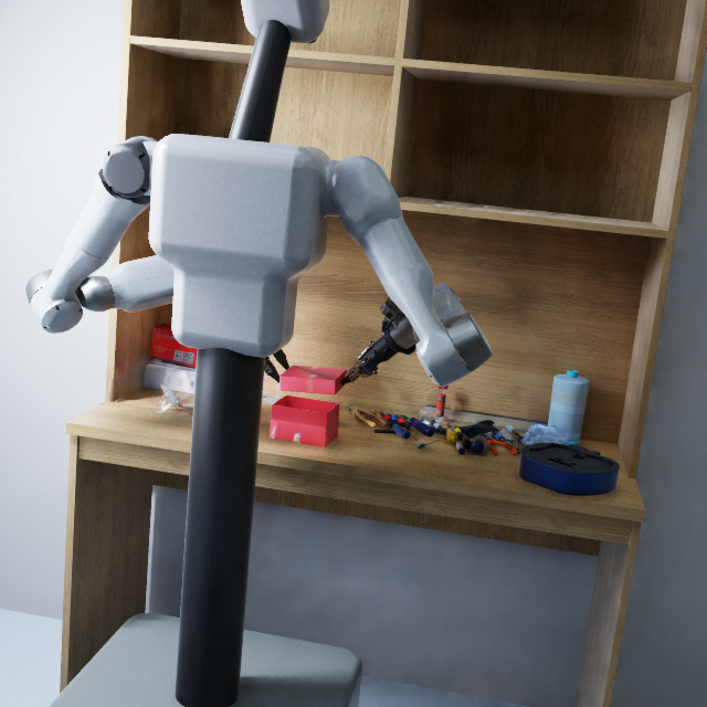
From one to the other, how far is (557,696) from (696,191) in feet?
4.328

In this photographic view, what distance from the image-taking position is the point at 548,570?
248.1 cm

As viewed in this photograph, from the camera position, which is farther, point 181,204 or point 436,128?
point 436,128

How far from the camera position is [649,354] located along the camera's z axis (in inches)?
79.86

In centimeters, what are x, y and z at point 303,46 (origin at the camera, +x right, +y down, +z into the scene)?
(-11.9, -72.9, 232.9)

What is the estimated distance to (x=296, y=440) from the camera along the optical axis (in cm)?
209.4

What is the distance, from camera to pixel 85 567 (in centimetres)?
223.5

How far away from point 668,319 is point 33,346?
163.2 centimetres

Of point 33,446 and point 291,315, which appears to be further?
point 33,446

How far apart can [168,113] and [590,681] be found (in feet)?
5.470

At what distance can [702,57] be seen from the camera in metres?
1.906

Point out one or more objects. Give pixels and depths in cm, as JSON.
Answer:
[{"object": "open red box", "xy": [309, 420], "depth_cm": 207.9}]

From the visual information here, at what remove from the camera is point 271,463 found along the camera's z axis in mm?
2015

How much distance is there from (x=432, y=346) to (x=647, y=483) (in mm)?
1018

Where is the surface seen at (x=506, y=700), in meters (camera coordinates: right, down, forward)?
(0.401, 0.910, 2.567)

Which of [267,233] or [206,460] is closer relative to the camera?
[267,233]

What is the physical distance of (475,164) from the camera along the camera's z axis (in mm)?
2307

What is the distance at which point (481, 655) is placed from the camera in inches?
100.65
